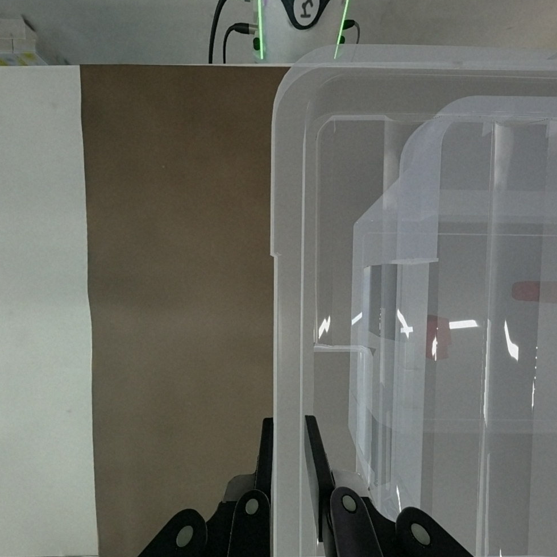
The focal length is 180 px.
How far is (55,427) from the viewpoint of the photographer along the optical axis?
0.279 meters

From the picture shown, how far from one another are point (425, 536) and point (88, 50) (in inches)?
55.54

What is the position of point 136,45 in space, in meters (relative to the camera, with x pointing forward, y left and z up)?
(0.706, 0.551, 0.884)

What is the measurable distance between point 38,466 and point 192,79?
0.676m

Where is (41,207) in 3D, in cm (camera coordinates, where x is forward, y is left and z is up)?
(28.2, 37.8, 11.0)

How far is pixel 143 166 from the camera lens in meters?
0.283

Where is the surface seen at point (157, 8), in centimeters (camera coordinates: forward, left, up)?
(61.7, 40.6, 88.6)

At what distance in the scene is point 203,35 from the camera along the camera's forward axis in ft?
2.244

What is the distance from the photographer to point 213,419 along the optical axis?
0.923 feet

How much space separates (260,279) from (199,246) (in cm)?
11.0

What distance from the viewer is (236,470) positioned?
0.281 m

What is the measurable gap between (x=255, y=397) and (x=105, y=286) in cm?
29.9

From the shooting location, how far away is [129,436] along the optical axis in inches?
10.96

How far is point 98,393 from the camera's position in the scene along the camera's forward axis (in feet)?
0.916

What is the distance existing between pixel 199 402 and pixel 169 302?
171 mm

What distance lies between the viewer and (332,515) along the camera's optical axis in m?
0.054

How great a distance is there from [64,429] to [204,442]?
23.2 centimetres

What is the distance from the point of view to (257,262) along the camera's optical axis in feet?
0.933
